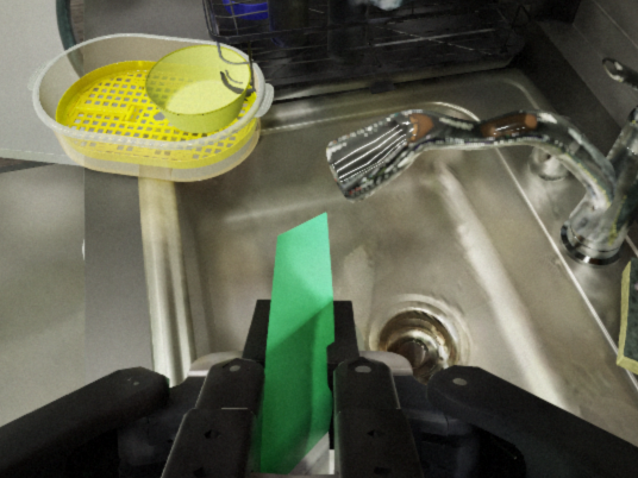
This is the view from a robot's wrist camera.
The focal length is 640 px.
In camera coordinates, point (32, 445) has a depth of 4 inches.
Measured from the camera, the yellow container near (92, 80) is 30 inches away.
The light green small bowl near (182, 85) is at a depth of 29 inches.
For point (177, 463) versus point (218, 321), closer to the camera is point (177, 463).
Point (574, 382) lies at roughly 26 inches from the camera.
